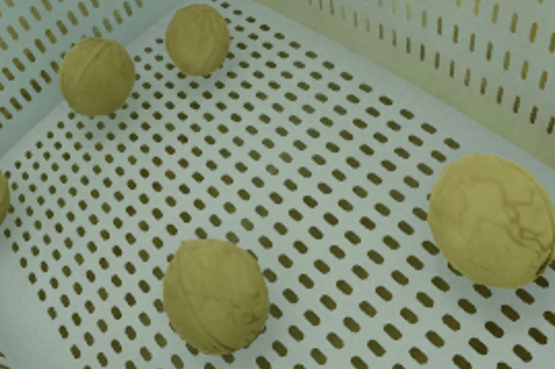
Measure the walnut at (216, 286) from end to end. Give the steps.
Real size ≈ 3.7 cm
Edges: (216, 239), (216, 354)
Apparent size = 354 - 239 = 115 px
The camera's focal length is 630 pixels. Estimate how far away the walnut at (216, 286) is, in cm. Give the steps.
Depth = focal length · real size / apparent size = 630 · 3.7 / 115 = 20.3 cm
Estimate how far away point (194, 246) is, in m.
0.20
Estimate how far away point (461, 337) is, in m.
0.20
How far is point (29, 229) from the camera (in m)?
0.28
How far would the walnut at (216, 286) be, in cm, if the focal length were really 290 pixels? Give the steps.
Depth = focal length · real size / apparent size = 290 · 3.7 / 115 = 9.3 cm
